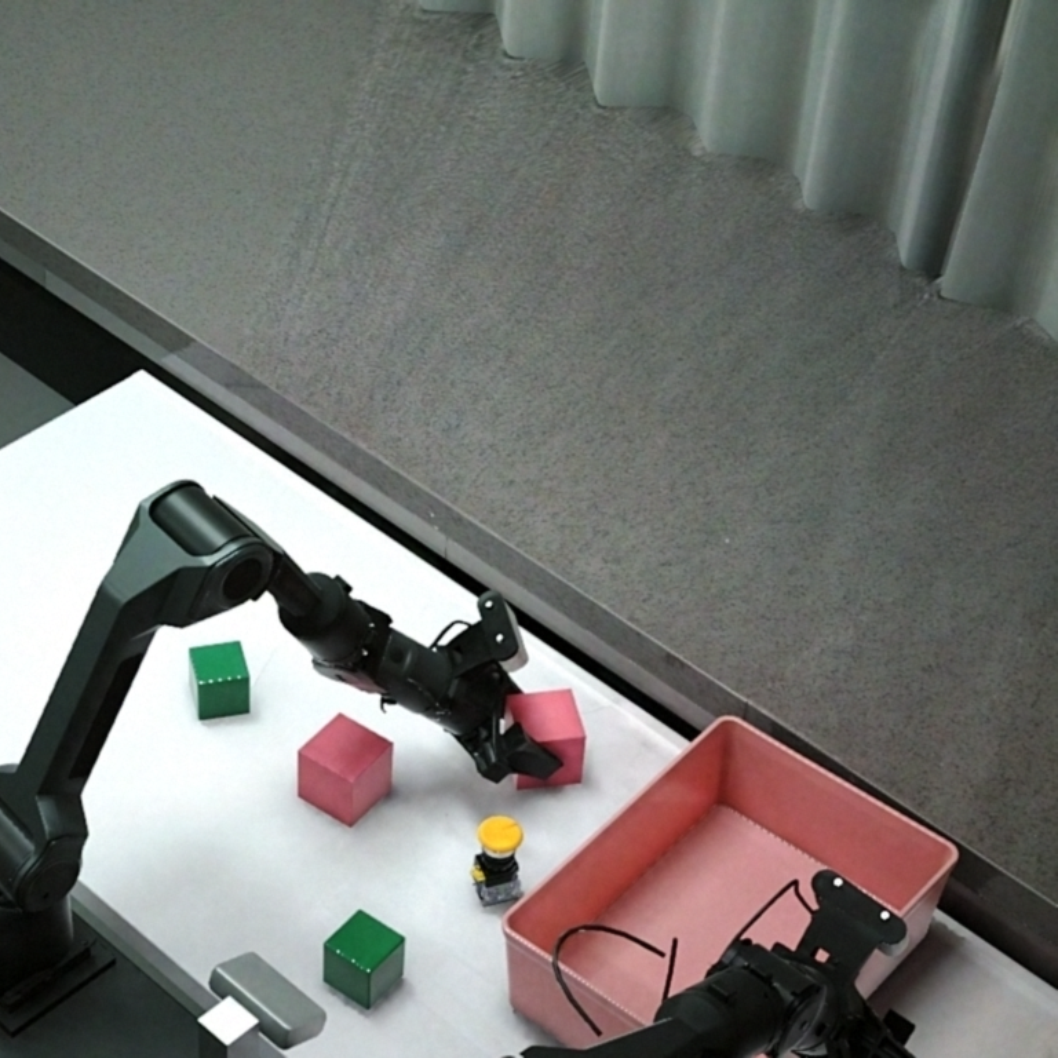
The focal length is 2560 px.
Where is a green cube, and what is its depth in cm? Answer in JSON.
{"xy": [372, 959], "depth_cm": 204.0}
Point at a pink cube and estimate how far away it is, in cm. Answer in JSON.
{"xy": [342, 748], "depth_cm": 219.8}
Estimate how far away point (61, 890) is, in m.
1.983
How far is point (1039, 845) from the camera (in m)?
2.083
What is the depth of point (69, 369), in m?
2.815
